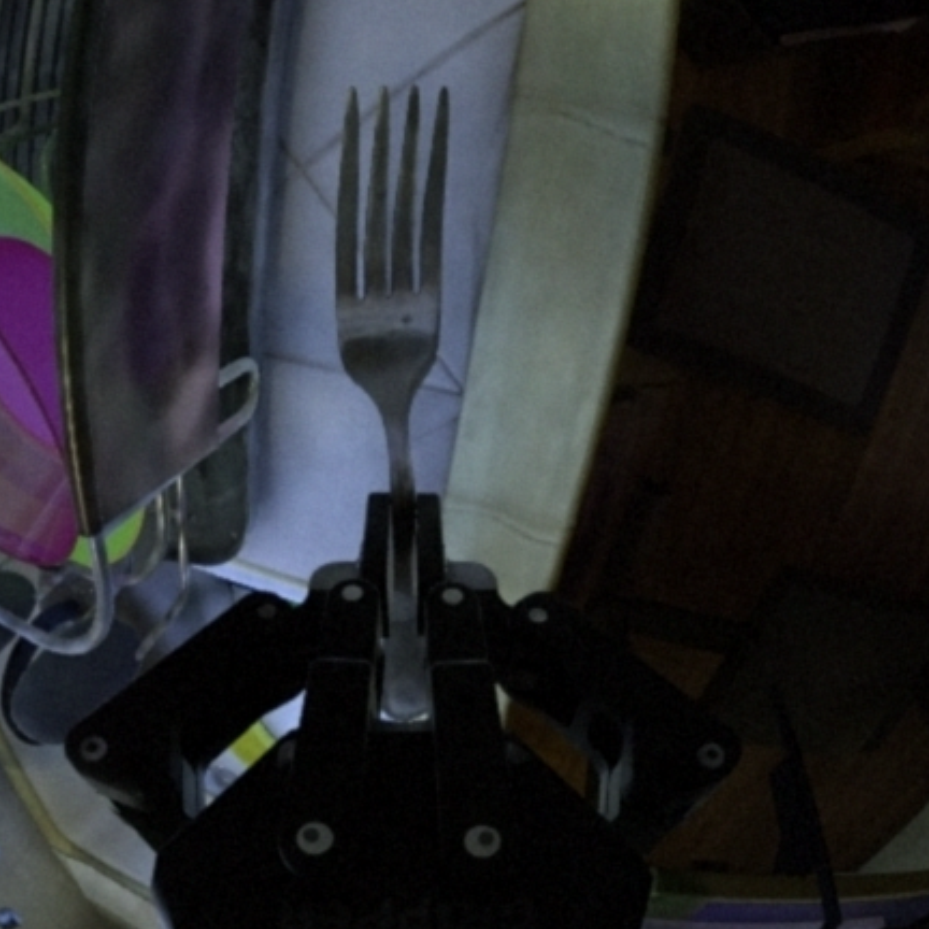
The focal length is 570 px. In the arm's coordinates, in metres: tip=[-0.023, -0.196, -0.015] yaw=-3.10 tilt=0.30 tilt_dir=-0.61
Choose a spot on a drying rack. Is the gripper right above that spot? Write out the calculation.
Drying rack: pixel (50, 46)
Spot straight below the gripper: (447, 439)
Gap right in the image ≈ -0.175 m
Gap up in the image ≈ 0.181 m
Image right, in the arm's axes = (cos(yaw), sin(yaw)) = (cos(-3.10), sin(-3.10)) = (-0.999, -0.042)
Image up, in the arm's axes = (-sin(yaw), cos(yaw)) = (0.042, -0.999)
Move = gap right * image right + gap up * image up = -0.175 * (-0.999, -0.042) + 0.181 * (0.042, -0.999) = (0.182, -0.173) m
Goal = tip + move = (-0.023, -0.196) + (0.182, -0.173) = (0.159, -0.369) m
Length of the move = sqrt(0.182^2 + (-0.173)^2) = 0.251 m
Lined up (within 0.02 m)? 0.251 >= 0.02, so no
